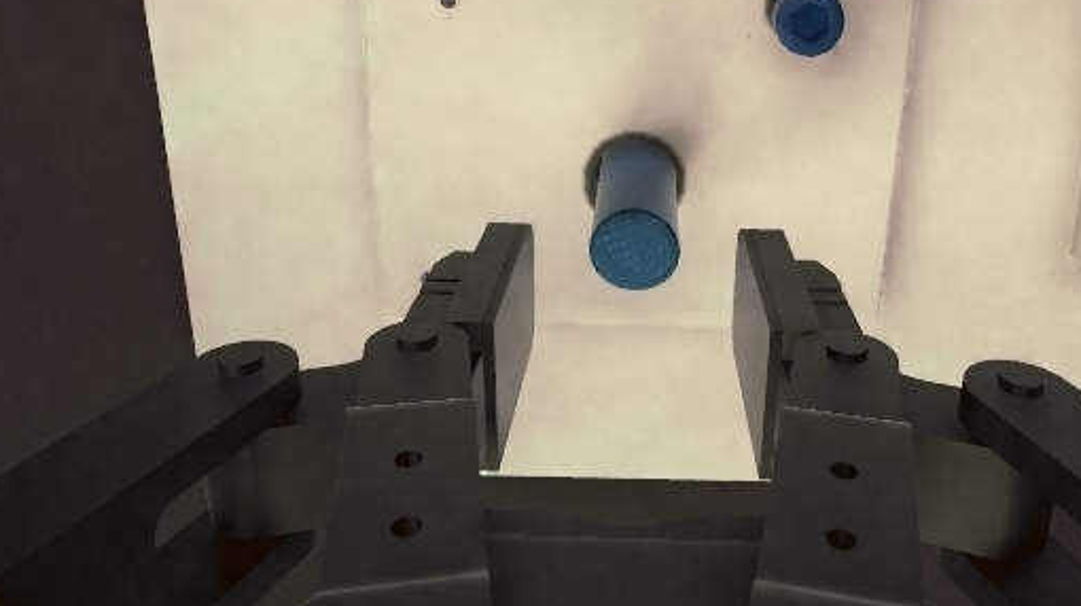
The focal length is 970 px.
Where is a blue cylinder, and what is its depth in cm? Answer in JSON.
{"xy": [624, 206], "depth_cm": 16.7}
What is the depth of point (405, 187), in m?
0.207
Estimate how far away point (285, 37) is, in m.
0.205
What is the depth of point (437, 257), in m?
0.212
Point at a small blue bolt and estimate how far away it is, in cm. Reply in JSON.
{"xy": [810, 11], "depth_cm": 17.9}
